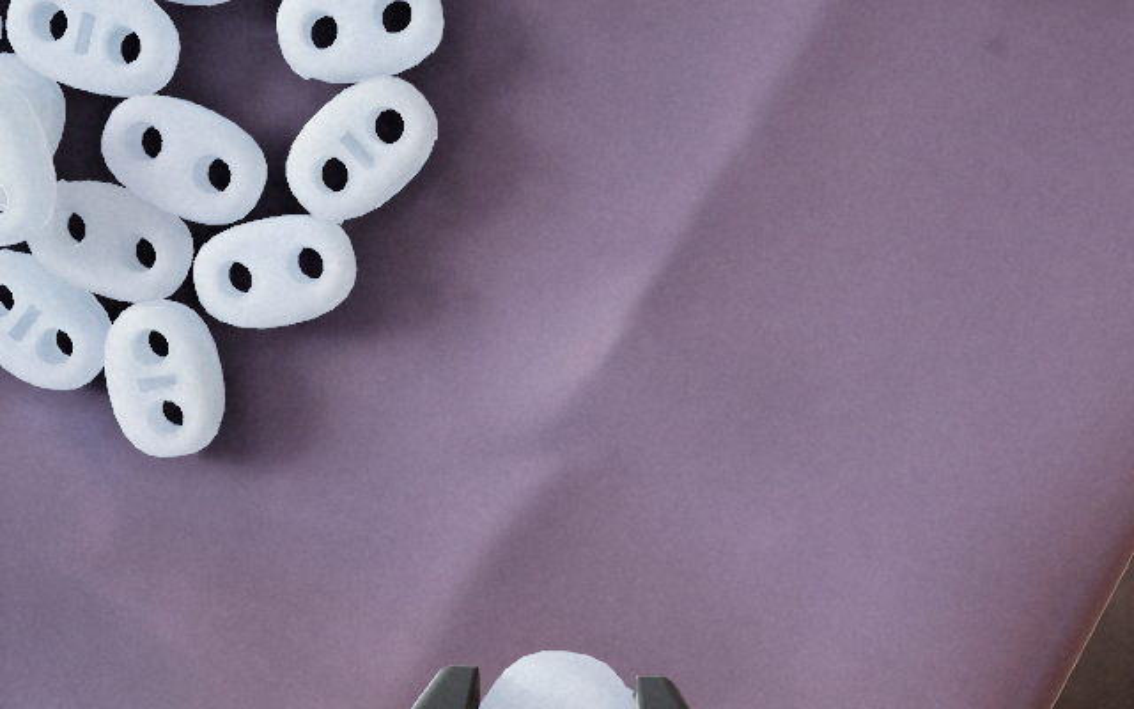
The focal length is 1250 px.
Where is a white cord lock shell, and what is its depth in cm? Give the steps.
Pixel: (204, 128)
Edges: (108, 120), (260, 196)
Span in pixels = √((260 - 108)² + (196 - 120)²) = 170 px
Real span ≈ 2.2 cm
Depth = focal length × real span / span in pixels = 1250 × 2.2 / 170 = 16.2 cm
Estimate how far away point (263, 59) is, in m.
0.177
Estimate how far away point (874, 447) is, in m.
0.185
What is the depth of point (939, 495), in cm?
18.6
